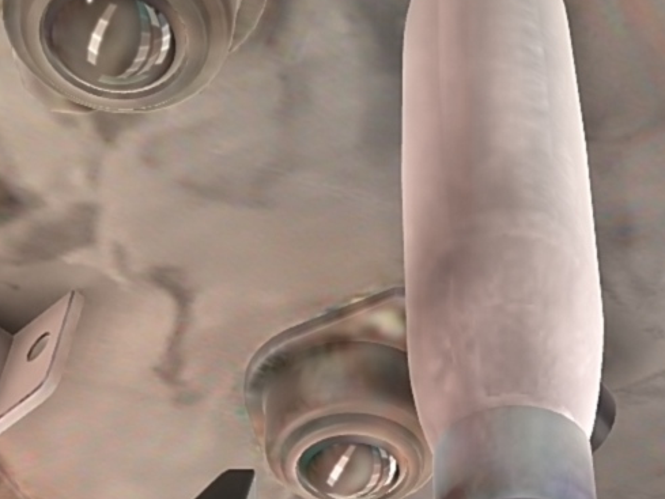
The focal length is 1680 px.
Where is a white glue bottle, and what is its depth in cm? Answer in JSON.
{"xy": [535, 480], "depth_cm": 15.0}
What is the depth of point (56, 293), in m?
0.23
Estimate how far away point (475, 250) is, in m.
0.15
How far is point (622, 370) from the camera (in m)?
0.24
